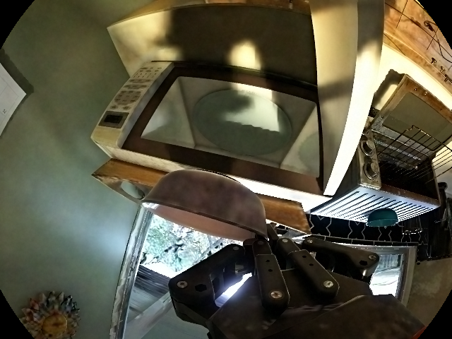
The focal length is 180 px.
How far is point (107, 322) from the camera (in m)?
0.478
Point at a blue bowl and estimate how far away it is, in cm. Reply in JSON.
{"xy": [386, 217], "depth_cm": 33.6}
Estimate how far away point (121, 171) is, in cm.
35.4
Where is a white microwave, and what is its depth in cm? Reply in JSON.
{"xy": [252, 121], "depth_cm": 50.7}
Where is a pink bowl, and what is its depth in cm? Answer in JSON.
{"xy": [199, 190], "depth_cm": 11.0}
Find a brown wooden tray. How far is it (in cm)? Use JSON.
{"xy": [134, 171], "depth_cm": 35.5}
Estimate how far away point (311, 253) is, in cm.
10.5
